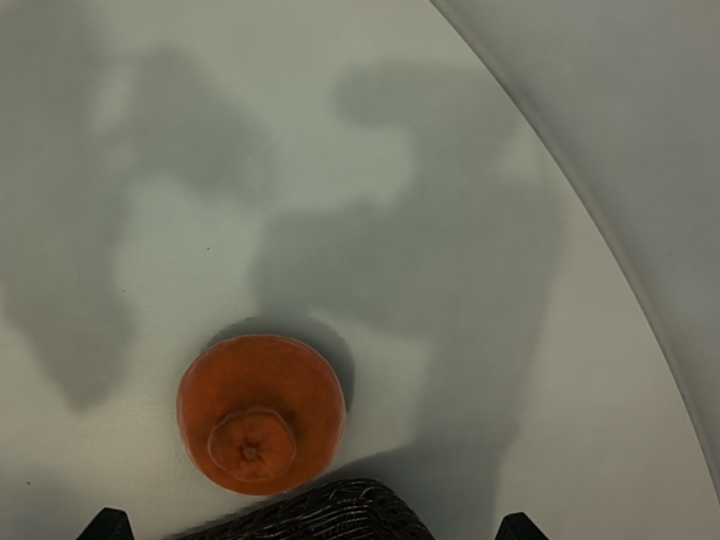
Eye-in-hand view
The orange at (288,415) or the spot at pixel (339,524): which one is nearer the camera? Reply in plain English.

Of the orange at (288,415) and the spot at pixel (339,524), the lower depth value goes to the orange at (288,415).

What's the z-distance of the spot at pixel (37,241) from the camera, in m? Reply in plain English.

The photo places the spot at pixel (37,241) at a depth of 0.229 meters.

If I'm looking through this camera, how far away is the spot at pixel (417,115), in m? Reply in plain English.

Along the camera's viewing axis, the spot at pixel (417,115) is 0.278 meters out.

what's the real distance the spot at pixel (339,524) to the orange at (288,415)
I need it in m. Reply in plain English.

Taking depth into account, the spot at pixel (339,524) and the orange at (288,415) are 0.097 meters apart.

